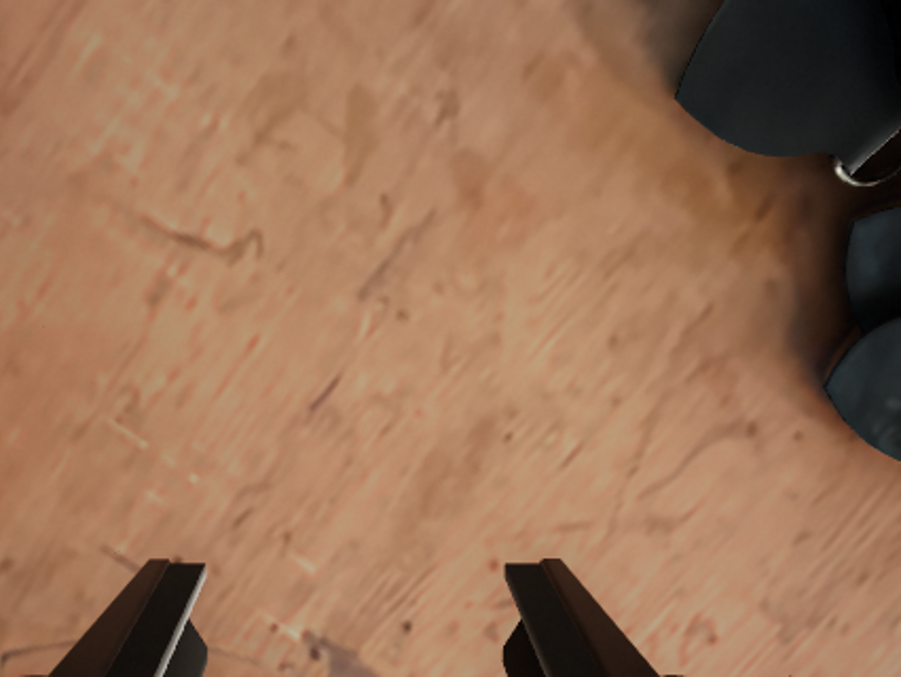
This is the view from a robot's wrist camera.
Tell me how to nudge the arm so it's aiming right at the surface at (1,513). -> Left by 8.5 cm; up by 1.2 cm
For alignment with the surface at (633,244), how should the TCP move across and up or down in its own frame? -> Right by 6.6 cm; up by 7.6 cm
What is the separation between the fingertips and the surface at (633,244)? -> 10.5 cm
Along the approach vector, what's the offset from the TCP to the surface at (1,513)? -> 2.1 cm
